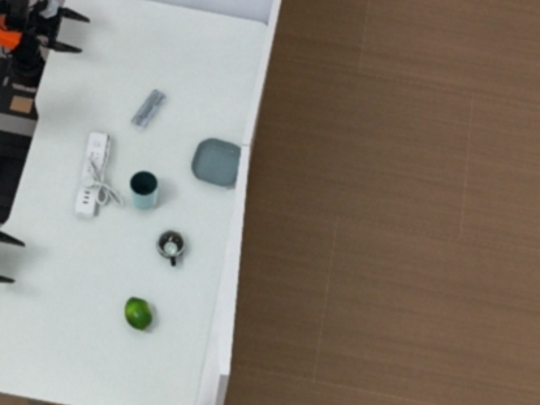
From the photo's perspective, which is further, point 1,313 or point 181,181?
point 181,181

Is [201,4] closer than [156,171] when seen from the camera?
No

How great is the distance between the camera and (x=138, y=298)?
2.467m

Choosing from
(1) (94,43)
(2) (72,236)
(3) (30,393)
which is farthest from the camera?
(1) (94,43)

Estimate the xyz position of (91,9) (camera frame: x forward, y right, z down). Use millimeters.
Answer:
(2870, -515, -556)

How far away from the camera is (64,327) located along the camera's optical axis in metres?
2.468

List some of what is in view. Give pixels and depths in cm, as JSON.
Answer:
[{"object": "green mango", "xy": [139, 318], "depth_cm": 243.5}, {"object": "light blue cup", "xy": [147, 186], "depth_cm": 262.6}, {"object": "grey blue dish", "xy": [211, 158], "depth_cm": 270.8}, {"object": "white power strip", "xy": [93, 154], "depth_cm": 264.4}, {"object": "glass container", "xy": [175, 246], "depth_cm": 258.4}]

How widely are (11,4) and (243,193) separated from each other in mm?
1018

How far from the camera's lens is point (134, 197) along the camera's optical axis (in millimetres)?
2555

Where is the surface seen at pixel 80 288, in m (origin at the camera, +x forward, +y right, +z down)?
(2.515, -0.482, 0.218)

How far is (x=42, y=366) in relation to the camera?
7.943 ft

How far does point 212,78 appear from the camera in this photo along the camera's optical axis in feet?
9.241

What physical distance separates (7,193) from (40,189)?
0.148 m

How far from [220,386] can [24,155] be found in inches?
47.93

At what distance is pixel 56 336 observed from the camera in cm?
245.6

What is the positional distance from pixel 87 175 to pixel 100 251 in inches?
8.33

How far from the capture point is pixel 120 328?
8.146ft

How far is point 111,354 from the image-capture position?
8.046 ft
